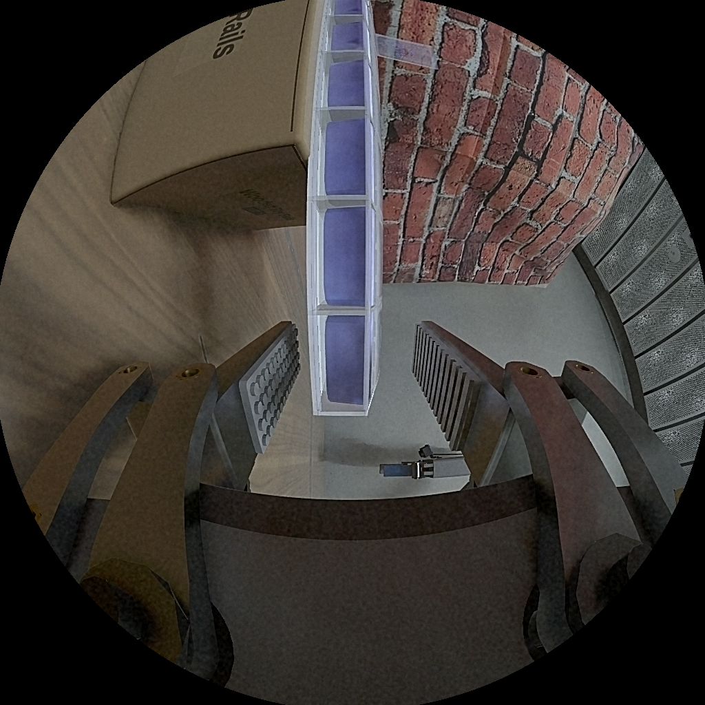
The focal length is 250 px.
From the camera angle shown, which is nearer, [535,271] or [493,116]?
[493,116]

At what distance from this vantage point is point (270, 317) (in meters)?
0.233

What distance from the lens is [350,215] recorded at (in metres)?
0.061

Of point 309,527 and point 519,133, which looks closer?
point 309,527

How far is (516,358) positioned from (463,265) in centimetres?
40.7

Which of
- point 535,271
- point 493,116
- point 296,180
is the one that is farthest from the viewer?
point 535,271

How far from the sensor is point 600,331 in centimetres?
85.8

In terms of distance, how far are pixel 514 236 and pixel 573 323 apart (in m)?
0.685

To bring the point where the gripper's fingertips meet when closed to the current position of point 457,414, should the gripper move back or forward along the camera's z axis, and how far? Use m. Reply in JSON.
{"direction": "back", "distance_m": 0.048}

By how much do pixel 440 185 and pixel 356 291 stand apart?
1.924ft

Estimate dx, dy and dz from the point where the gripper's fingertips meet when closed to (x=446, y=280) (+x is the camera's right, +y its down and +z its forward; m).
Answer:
(0.310, -0.236, 0.652)

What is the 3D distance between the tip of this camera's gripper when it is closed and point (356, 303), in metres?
0.037

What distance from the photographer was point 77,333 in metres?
0.040

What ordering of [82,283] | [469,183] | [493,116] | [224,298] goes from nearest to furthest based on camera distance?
[82,283], [224,298], [493,116], [469,183]

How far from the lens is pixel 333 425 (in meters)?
0.693

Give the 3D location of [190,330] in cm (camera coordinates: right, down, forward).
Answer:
(-8.1, -1.1, 10.5)

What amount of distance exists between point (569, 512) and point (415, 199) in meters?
0.637

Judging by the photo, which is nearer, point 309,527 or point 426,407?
point 309,527

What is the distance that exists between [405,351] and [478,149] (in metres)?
0.615

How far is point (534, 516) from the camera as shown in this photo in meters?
0.017

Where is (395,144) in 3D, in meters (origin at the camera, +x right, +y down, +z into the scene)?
(0.087, -0.421, 0.372)

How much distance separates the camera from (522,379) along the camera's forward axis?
0.038 m

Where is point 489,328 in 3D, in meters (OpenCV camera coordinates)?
(0.516, -0.092, 0.834)

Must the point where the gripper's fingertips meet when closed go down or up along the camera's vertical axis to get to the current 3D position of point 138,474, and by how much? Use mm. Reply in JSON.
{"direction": "down", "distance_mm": 15}

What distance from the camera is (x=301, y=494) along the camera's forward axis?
0.340 meters

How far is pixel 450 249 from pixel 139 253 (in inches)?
29.87

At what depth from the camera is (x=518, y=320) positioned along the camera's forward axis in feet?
2.805
